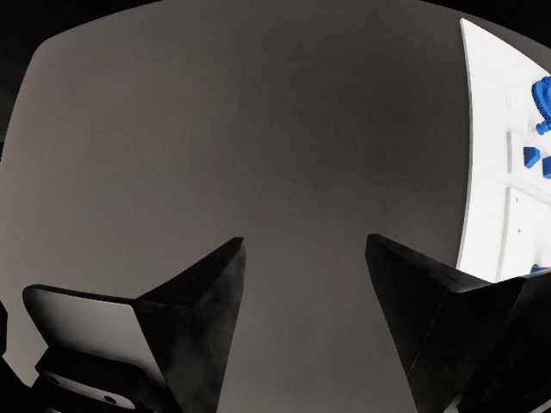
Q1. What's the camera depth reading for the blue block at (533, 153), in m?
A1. 0.19 metres.

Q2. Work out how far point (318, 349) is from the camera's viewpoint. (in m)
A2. 0.20 metres.

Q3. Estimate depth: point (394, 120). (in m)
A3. 0.22 metres.

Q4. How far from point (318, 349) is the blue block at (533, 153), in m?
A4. 0.28 metres.

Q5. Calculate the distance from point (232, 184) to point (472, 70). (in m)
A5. 0.29 metres.

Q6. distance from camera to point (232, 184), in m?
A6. 0.22 metres.

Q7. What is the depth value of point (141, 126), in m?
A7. 0.23 metres.

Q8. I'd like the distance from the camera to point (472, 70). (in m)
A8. 0.23 metres.

